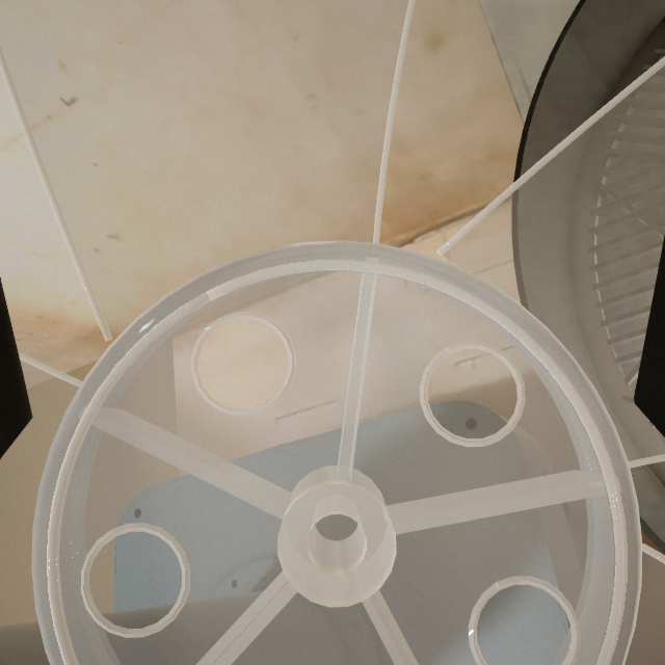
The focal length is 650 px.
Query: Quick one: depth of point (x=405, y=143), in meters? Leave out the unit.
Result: 0.972
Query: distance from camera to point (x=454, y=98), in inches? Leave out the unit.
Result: 35.3
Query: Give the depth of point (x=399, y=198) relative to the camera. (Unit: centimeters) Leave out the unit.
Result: 110.1
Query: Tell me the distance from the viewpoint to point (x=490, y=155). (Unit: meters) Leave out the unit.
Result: 1.028
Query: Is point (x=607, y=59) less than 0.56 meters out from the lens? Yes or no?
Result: Yes.
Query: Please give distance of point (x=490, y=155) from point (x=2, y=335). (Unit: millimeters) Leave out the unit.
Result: 1023
